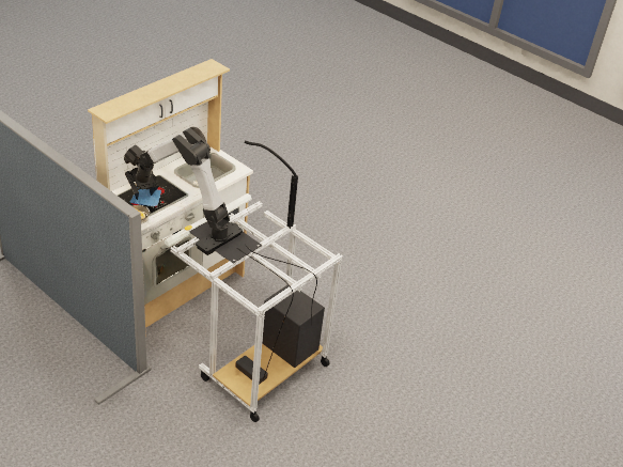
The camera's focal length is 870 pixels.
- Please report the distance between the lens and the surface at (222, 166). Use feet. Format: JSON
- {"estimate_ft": 12.9}
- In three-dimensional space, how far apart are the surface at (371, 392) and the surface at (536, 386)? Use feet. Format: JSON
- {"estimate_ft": 2.5}
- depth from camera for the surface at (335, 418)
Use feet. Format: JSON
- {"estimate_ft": 12.0}
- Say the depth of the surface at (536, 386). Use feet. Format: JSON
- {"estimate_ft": 12.8}
